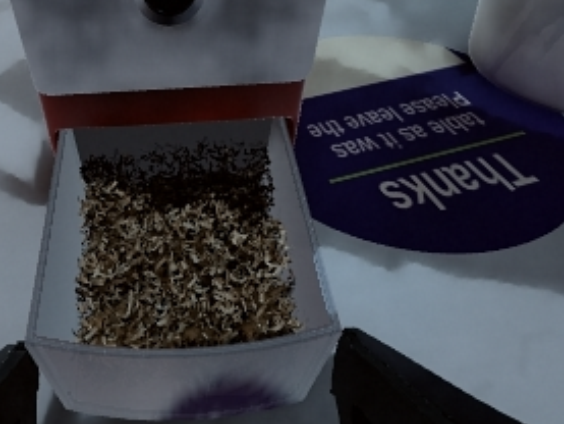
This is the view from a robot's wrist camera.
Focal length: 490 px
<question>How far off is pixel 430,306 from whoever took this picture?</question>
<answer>about 6 inches</answer>
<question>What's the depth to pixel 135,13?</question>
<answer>about 3 inches</answer>
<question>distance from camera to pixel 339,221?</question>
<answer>about 6 inches</answer>
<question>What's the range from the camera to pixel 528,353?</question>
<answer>about 6 inches</answer>
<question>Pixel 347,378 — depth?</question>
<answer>about 4 inches</answer>
